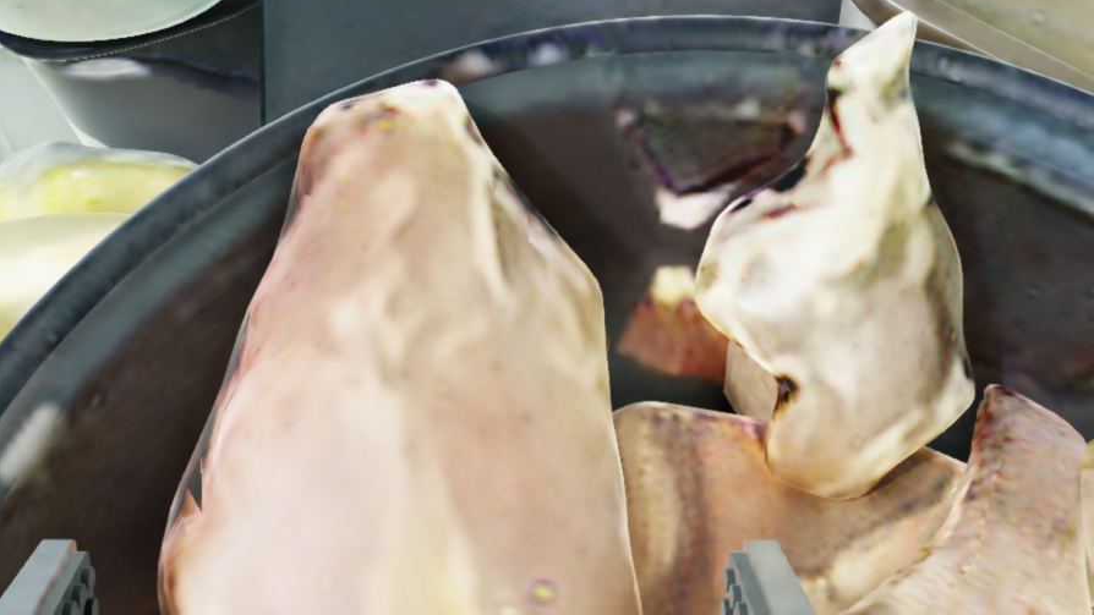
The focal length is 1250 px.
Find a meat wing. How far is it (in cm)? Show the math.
Pixel: (878, 311)
Edges: (695, 287), (954, 240)
Size in pixels = sqrt((954 - 695)^2 + (287 - 240)^2) = 263 px
True size: about 4.7 cm
Depth = focal length * true size / size in pixels = 1250 * 4.7 / 263 = 22.3 cm
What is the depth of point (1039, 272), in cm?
25.2
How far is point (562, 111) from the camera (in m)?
0.25
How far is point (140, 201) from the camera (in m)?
1.03
